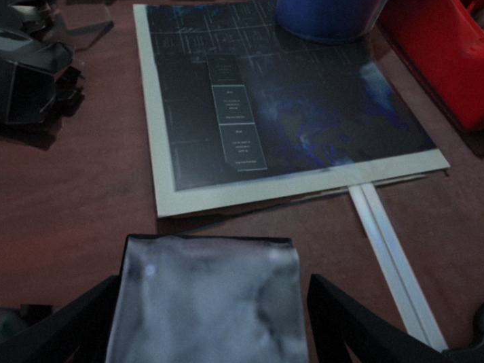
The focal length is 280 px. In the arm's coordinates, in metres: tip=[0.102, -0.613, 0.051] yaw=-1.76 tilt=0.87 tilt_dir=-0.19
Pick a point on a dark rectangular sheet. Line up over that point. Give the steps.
Dark rectangular sheet: pixel (321, 135)
Going straight down, the gripper lands at: (214, 300)
Error right in the picture ≈ 0.079 m
Error up in the picture ≈ 0.120 m
Picture right, in the arm's axes = (cos(yaw), sin(yaw)) = (cos(-1.76), sin(-1.76)) = (-0.188, -0.982)
Picture up, in the arm's axes = (-sin(yaw), cos(yaw)) = (0.982, -0.188)
Move = error right × picture right + error up × picture up = 0.079 × (-0.188, -0.982) + 0.120 × (0.982, -0.188) = (0.103, -0.100) m
Goal = tip + move = (0.102, -0.613) + (0.103, -0.100) = (0.205, -0.713) m
Distance to move = √(0.103² + (-0.100)²) = 0.144 m
Lined up before the move (within 0.02 m)? 0.144 ≥ 0.02, so no
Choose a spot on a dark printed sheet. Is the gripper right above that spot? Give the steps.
Dark printed sheet: pixel (241, 135)
Going straight down, the gripper lands at: (214, 300)
Error right in the picture ≈ 0.015 m
Error up in the picture ≈ 0.113 m
Picture right, in the arm's axes = (cos(yaw), sin(yaw)) = (cos(-1.76), sin(-1.76)) = (-0.188, -0.982)
Picture up, in the arm's axes = (-sin(yaw), cos(yaw)) = (0.982, -0.188)
Move = error right × picture right + error up × picture up = 0.015 × (-0.188, -0.982) + 0.113 × (0.982, -0.188) = (0.108, -0.036) m
Goal = tip + move = (0.102, -0.613) + (0.108, -0.036) = (0.210, -0.649) m
Distance to move = √(0.108² + (-0.036)²) = 0.114 m
Lined up (within 0.02 m)? 0.114 ≥ 0.02, so no
